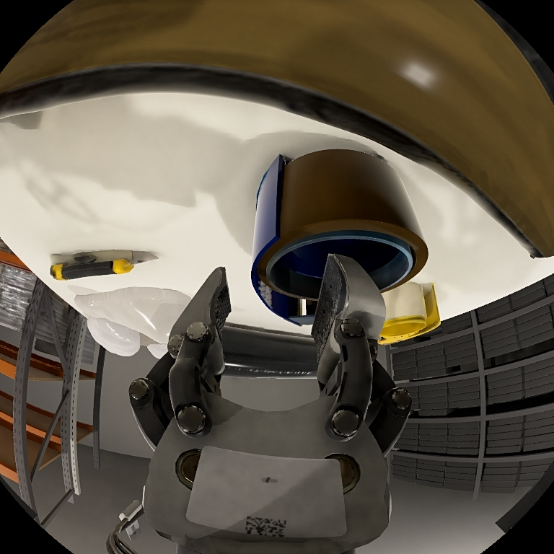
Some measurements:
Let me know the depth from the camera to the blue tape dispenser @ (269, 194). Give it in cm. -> Roughly 11 centimetres from the viewpoint.
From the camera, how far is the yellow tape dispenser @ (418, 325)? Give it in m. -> It's about 0.28 metres away.
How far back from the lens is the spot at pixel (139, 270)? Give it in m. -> It's roughly 0.25 metres from the lens.
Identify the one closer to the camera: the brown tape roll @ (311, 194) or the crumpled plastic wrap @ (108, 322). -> The brown tape roll is in front.
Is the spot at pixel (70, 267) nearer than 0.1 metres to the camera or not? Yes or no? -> No
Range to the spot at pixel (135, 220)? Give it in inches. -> That's 7 inches.
